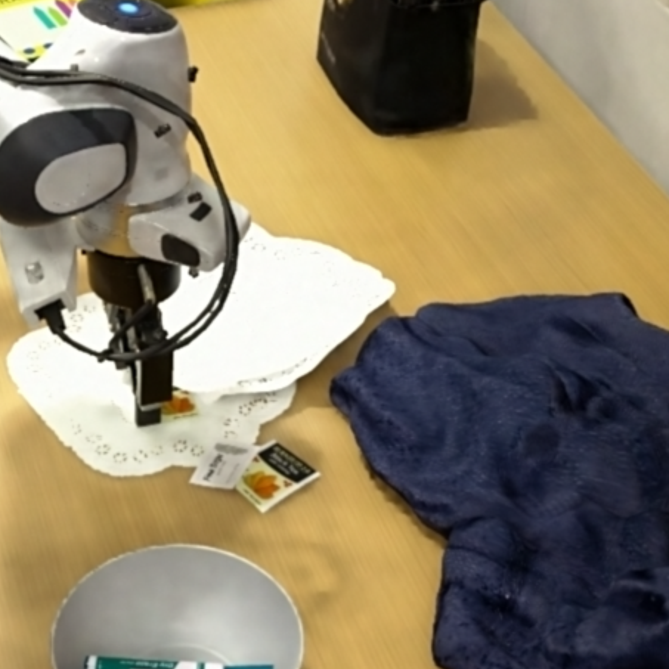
1. Checking: how far is the navy blue cloth at pixel (618, 473) from my camera right now (cm)? Round it. Number only.
117
2. What distance separates the spot at (457, 415) from the camera (cm)? Round it. Number only.
119
3. Please report the distance between the lens and the marker at pixel (138, 668). (Unit: cm) Round it. Number only.
98
4. Is the doily at pixel (273, 344) more than 50 centimeters from where the picture was taken?
yes
5. Where along the depth axis is the white paper doilies at pixel (70, 389), counting from the camera (cm)? Round it. Number only.
124
6. So how far is the white paper doilies at pixel (70, 389) from the navy blue cloth at pixel (618, 473) (cm)? Round it. Number only.
46
7. Which sits closer to the camera, the spot at (418, 70) or the spot at (108, 353), in this frame?
spot at (108, 353)
8. Which is closer to where the photo was taken from, the spot at (530, 9) or the spot at (321, 465)?
spot at (321, 465)
